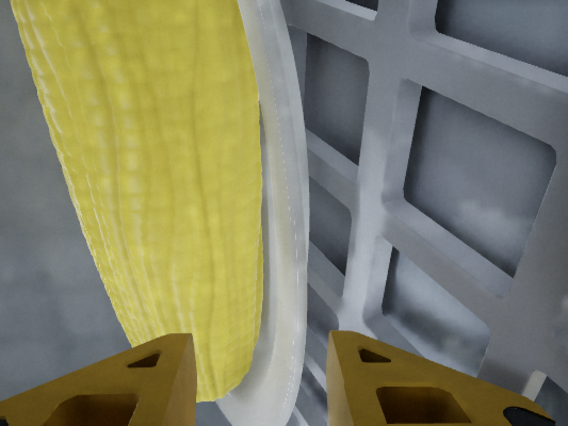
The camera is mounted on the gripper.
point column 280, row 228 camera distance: 3.9 in
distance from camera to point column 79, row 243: 9.8 in
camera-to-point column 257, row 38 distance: 3.3 in
